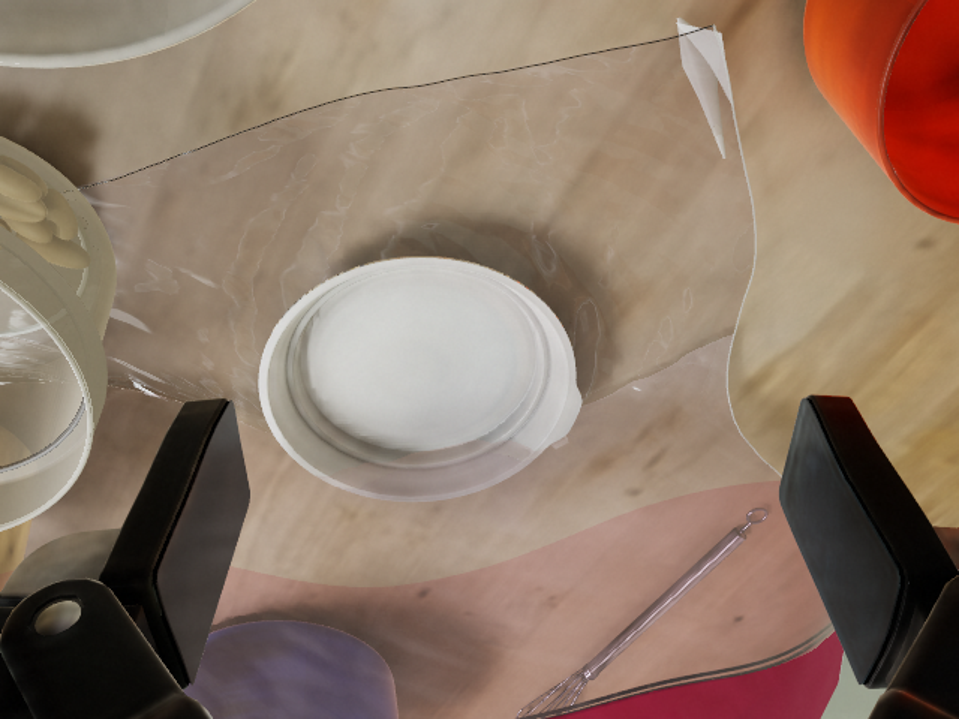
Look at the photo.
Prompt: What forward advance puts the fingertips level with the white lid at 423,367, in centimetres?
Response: 10.9

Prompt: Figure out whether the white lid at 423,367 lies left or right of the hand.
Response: left

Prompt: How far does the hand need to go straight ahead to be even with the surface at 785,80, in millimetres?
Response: 116

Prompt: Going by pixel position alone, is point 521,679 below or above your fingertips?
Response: Below

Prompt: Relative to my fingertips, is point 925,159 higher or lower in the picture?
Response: Higher

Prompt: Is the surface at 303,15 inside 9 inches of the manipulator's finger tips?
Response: Yes

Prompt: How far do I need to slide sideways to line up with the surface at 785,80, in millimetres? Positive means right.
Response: 76

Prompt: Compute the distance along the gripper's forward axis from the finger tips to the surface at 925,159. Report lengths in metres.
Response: 0.090

